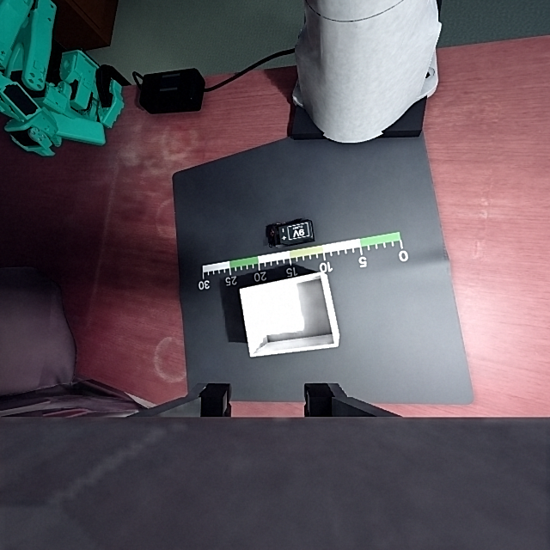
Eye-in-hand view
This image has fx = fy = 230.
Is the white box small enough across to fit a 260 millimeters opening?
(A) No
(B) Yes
(B) Yes
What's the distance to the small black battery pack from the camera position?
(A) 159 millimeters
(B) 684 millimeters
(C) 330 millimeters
(C) 330 millimeters
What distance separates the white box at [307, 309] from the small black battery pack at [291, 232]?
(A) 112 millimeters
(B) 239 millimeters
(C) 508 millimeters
(A) 112 millimeters
